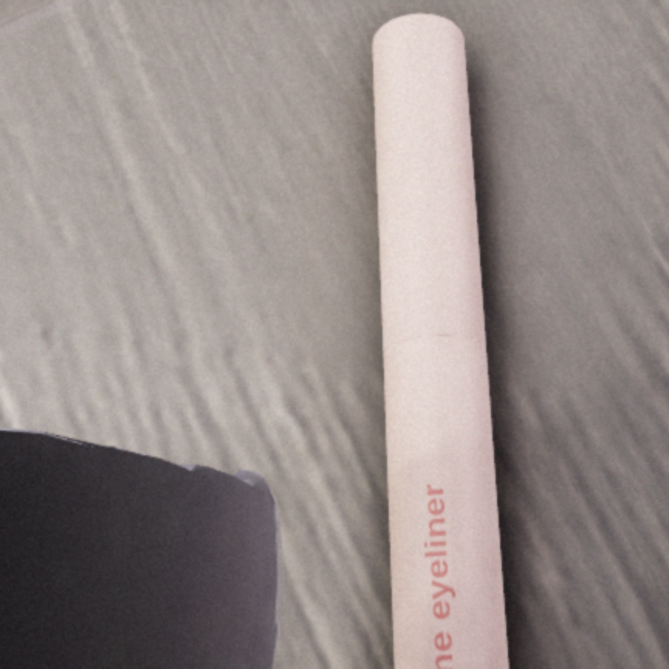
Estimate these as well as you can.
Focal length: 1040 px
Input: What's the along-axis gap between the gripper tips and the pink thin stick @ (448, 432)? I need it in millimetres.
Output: The pink thin stick @ (448, 432) is 30 millimetres ahead.
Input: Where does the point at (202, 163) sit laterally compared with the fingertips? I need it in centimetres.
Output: For the point at (202, 163): 3.4 centimetres left.
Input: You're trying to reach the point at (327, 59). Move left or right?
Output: I'm going with left.
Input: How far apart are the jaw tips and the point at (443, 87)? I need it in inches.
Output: Looks like 2.6 inches.
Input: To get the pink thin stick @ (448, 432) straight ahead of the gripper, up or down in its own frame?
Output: In gripper coordinates, pointing straight at the pink thin stick @ (448, 432) requires the gripper to move down.
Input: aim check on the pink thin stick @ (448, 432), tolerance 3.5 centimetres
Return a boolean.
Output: true
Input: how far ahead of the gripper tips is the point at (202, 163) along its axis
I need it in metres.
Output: Approx. 0.068 metres.
